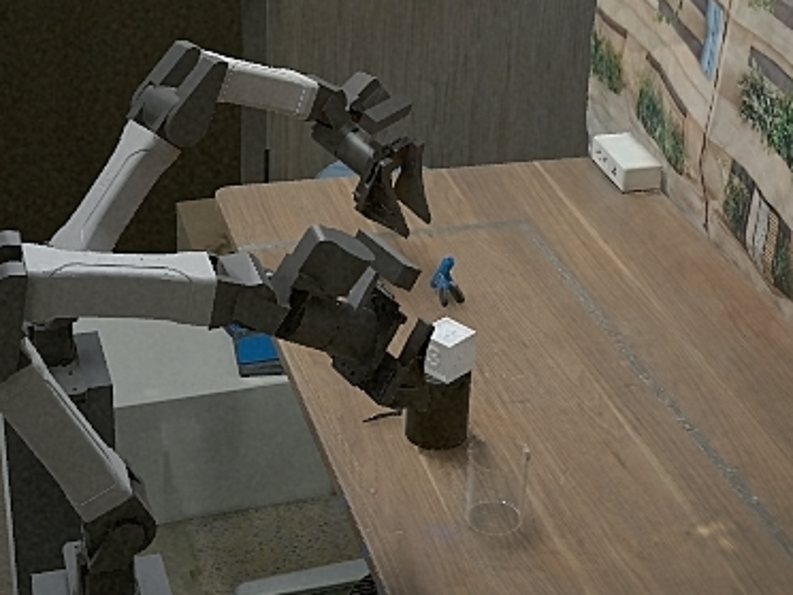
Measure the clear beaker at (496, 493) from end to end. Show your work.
Physical span: about 11.6 cm
Endpoints: (495, 534), (499, 435)
Span in the image = sqrt((499 - 495)^2 + (534 - 435)^2) = 99 px
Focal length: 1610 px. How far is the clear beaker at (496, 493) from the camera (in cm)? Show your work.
Distance from the camera = focal length * physical span / span in the image = 1610 * 11.6 / 99 = 188.6 cm
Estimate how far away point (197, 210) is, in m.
3.763
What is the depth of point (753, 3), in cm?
233.8
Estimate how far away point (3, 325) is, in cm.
149.0
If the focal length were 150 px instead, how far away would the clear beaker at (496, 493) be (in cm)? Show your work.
Distance from the camera = focal length * physical span / span in the image = 150 * 11.6 / 99 = 17.6 cm
